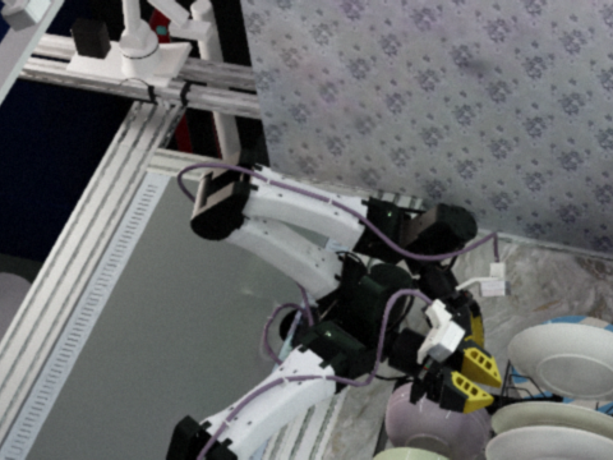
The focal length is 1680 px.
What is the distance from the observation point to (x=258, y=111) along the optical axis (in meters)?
2.947

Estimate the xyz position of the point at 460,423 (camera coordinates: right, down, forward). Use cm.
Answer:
(22.1, 27.8, 242.2)

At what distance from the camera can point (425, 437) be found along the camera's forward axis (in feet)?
7.992

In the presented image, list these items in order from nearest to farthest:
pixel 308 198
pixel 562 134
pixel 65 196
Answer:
pixel 308 198, pixel 562 134, pixel 65 196

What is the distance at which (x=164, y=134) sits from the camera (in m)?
3.076

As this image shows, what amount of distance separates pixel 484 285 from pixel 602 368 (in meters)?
0.291

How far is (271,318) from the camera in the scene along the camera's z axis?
274.1 centimetres

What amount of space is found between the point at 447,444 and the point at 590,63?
0.611 m

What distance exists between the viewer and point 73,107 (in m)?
3.658

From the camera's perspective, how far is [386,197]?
2.917 m

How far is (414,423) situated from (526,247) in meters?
0.499

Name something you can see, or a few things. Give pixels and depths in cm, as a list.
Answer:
- white plate (600, 364): 223.3 cm

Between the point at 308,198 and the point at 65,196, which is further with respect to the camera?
the point at 65,196

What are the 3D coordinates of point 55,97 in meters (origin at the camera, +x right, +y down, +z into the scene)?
(-0.534, -0.281, 3.566)

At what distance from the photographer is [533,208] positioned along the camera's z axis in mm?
2829

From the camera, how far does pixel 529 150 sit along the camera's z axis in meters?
2.723

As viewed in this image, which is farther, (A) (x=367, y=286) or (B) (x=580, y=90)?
(B) (x=580, y=90)

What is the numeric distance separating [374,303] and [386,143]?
713 millimetres
